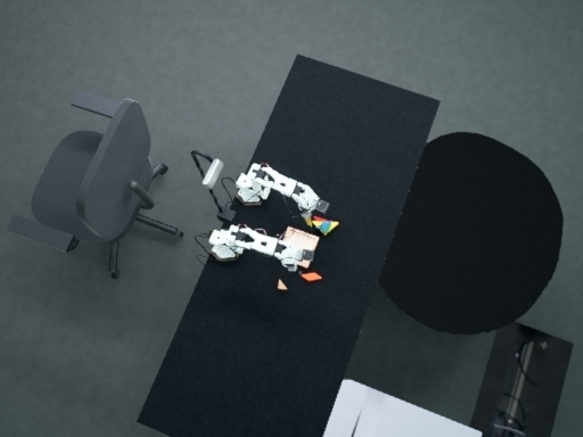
(1) What distance is the surface at (527, 228) from the camera at?
A. 4.85 m
B. 1.07 m
C. 0.50 m
D. 2.27 m
Solution: D
(2) The surface at (263, 0) to the surface at (378, 348), how far?
A. 0.94 m
B. 2.06 m
C. 0.43 m
Solution: B
(3) Given 2 m, is the surface at (37, 341) nearer the camera than that?
A. No
B. Yes
Solution: A
(4) Is the surface at (263, 0) at less than 6 m from the camera?
A. No
B. Yes
Solution: B
(5) Checking: how far is the surface at (378, 348) from my camera right now?
A. 11.17 m
B. 5.50 m
C. 1.34 m
D. 2.71 m
Solution: D
(6) Does the gap between the lens and the surface at (333, 213) exceed 4.9 m?
A. Yes
B. No
Solution: B
(7) For this image, determine the depth of the surface at (476, 99).
A. 3.07 m
B. 1.82 m
C. 1.08 m
D. 0.64 m
Solution: A
